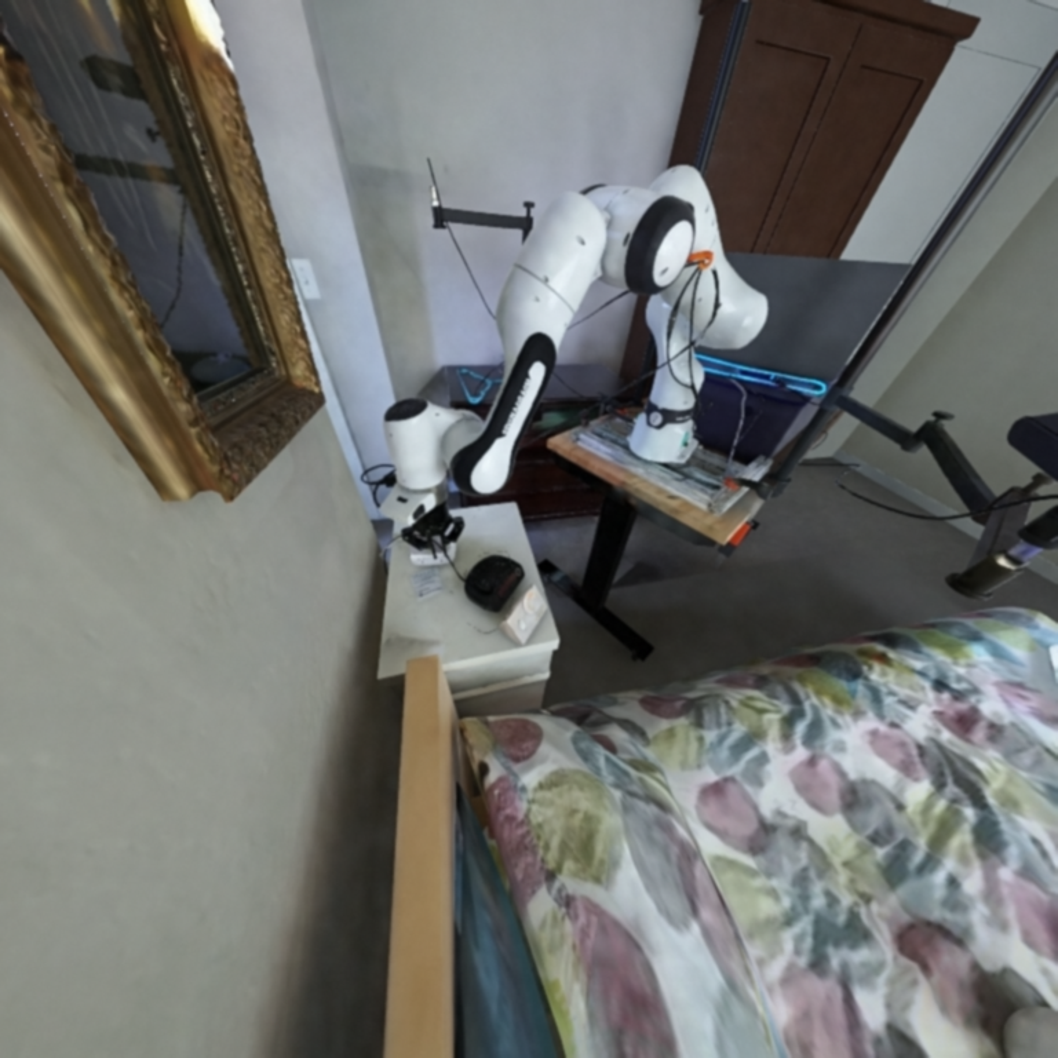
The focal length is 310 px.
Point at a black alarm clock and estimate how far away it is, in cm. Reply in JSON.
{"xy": [488, 584], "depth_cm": 68.3}
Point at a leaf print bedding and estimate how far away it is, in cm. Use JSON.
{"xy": [610, 868], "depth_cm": 43.4}
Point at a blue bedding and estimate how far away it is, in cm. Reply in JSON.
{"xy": [498, 1009], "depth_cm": 36.6}
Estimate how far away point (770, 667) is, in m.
0.94
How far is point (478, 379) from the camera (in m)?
1.47
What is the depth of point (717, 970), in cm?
41.0
